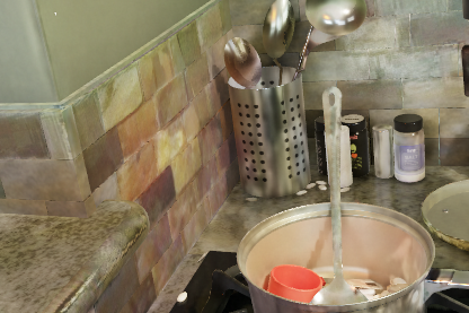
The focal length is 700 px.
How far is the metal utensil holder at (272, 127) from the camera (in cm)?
107.9
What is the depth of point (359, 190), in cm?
107.2
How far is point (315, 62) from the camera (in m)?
1.111
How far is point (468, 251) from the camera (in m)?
0.878
